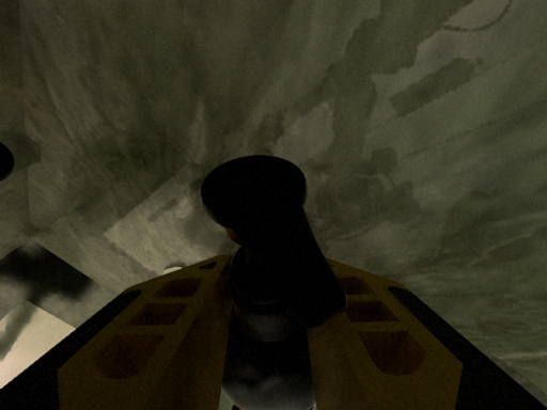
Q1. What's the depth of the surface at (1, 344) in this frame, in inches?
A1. 41.7 inches

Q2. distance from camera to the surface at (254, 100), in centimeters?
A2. 25.1 centimeters

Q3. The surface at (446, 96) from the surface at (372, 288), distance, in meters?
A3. 0.205 meters

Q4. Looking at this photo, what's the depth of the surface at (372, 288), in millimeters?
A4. 63 millimeters

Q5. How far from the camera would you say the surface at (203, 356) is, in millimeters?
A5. 58 millimeters

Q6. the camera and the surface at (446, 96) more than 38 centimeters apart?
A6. No

